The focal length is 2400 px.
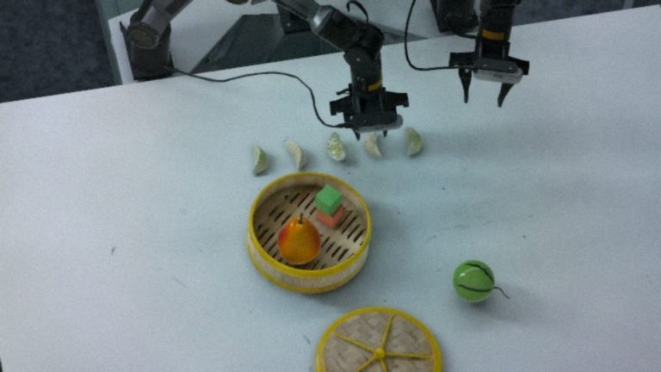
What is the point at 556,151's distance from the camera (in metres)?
4.484

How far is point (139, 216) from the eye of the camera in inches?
170.91

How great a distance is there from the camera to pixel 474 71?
4222 millimetres

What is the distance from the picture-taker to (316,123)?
176.49 inches

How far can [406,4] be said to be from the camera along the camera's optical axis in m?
4.684

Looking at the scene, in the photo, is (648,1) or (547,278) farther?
(648,1)

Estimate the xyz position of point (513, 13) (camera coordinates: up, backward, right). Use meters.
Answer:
(0.305, -4.232, 0.323)

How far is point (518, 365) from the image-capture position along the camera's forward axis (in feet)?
13.846

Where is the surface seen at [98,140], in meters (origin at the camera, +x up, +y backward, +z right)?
(0.083, -4.428, -0.429)

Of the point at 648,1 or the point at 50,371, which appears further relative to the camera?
the point at 648,1

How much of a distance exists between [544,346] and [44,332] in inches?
34.71

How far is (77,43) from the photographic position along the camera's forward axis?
5.486m

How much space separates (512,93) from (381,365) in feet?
2.214

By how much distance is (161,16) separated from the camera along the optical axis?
437.2 cm

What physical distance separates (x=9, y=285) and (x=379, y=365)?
67.3 cm

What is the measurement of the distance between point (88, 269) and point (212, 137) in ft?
1.198

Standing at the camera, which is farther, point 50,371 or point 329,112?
point 329,112
